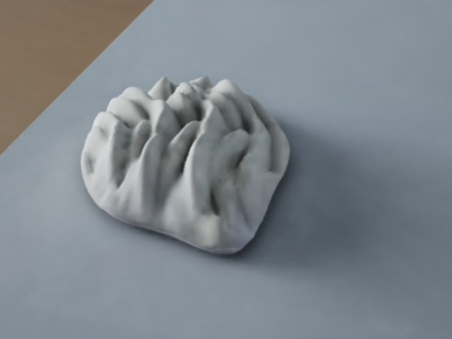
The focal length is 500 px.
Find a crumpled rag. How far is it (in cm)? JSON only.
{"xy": [233, 162], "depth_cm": 31.0}
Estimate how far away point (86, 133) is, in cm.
39.6
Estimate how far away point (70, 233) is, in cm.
32.1
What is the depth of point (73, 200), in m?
0.342
